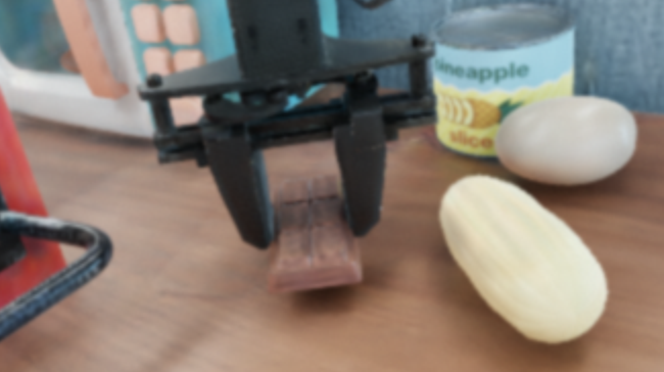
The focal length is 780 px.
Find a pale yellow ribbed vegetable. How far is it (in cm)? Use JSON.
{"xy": [528, 276], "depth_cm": 22.9}
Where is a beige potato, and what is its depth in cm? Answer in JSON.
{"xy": [601, 137], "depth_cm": 30.8}
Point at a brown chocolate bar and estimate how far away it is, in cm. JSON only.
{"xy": [325, 250], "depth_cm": 27.1}
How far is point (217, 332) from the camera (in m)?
0.276
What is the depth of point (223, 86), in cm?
25.8
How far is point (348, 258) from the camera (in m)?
0.270
